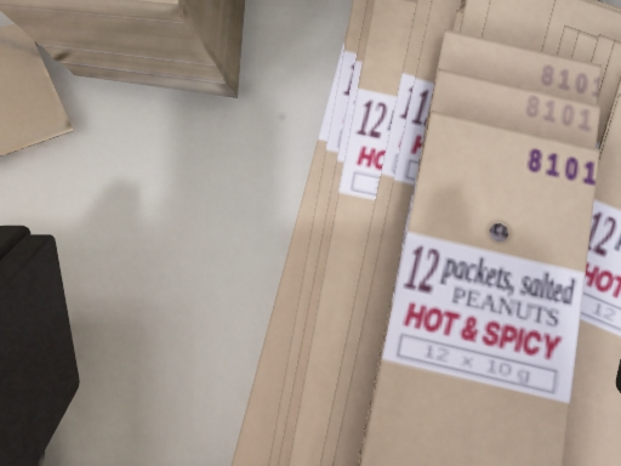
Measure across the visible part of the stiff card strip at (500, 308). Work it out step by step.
True span ≈ 4.4 cm
Edge pixels: (395, 287), (579, 324)
Apparent span = sqrt((579 - 395)^2 + (324 - 287)^2) = 188 px
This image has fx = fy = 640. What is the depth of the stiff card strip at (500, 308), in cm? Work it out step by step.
Distance = focal length * true span / apparent span = 640 * 4.4 / 188 = 15.0 cm
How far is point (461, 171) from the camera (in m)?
0.160
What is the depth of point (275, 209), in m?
0.173
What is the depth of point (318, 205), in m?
0.172
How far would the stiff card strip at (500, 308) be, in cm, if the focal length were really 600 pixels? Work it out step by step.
Distance = focal length * true span / apparent span = 600 * 4.4 / 188 = 14.0 cm
